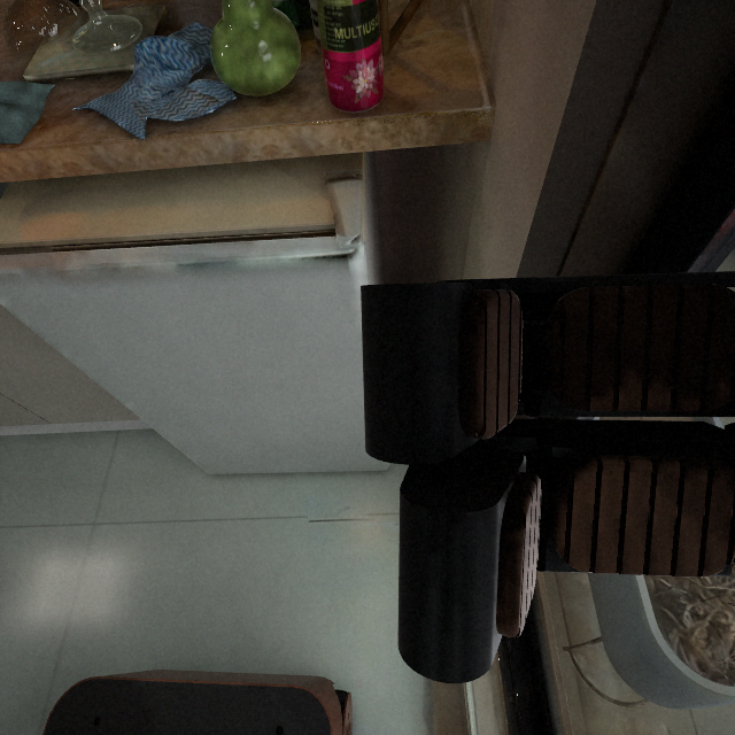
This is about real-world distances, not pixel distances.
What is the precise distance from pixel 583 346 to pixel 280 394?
776mm

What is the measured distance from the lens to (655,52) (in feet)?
0.905

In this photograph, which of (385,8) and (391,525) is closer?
(385,8)

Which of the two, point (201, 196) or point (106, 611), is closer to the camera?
point (201, 196)

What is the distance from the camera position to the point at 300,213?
0.558m

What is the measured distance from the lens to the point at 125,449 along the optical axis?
1.287m

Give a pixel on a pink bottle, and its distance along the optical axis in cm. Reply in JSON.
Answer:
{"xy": [342, 36], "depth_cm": 44.8}

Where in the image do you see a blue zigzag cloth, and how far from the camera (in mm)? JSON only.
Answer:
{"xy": [139, 100], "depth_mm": 542}

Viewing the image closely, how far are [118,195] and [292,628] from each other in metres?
0.918

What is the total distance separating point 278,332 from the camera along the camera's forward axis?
0.654 m

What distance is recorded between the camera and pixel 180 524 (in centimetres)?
117.4

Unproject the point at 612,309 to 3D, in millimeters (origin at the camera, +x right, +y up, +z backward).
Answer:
(34, 8, -65)

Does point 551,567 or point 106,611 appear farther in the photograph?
point 106,611

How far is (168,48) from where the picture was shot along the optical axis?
0.549 metres

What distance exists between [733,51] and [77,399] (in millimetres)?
1246

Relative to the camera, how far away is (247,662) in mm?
1015

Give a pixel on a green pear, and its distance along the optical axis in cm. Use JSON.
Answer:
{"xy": [258, 61], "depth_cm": 49.3}

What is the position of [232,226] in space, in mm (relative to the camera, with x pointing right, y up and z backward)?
(-158, 165, -555)

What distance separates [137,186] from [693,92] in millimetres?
590

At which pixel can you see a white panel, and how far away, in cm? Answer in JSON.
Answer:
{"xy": [277, 357], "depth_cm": 71.2}

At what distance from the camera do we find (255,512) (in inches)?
46.19
